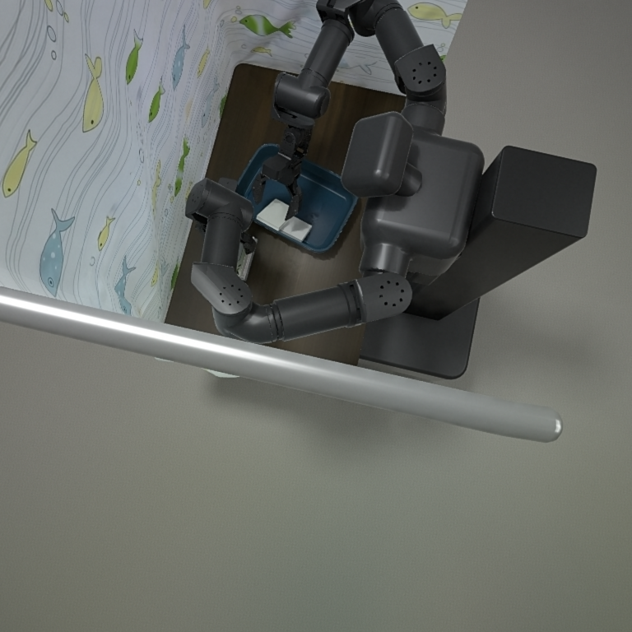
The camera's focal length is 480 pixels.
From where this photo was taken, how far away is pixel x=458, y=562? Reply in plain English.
The distance from the camera to pixel x=458, y=562 is 2.04 m.

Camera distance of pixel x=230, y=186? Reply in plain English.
Looking through the camera, pixel x=230, y=186 is about 1.20 m away.

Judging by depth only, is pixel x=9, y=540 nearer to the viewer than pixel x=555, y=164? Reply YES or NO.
NO

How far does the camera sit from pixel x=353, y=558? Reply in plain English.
From the lens, pixel x=353, y=558 is about 2.04 m away.

